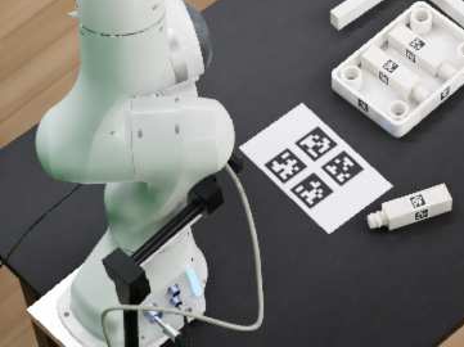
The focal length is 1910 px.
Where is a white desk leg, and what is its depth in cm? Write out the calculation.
Position in the image: (418, 207)
Edge pixels: (367, 223), (450, 195)
Size in the image = √((450 - 367)² + (223 - 195)²) = 88 px
Physical size ≈ 13.0 cm
Depth = focal length × physical size / size in the image = 1910 × 13.0 / 88 = 282.2 cm
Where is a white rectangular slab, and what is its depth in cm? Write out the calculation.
Position in the image: (375, 107)
Edge pixels: (379, 32), (440, 103)
Size in the image = √((440 - 379)² + (103 - 32)²) = 94 px
Physical size ≈ 15.4 cm
Depth = focal length × physical size / size in the image = 1910 × 15.4 / 94 = 312.9 cm
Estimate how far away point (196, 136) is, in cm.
244.1
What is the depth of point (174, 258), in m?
2.643
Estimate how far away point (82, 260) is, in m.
2.803
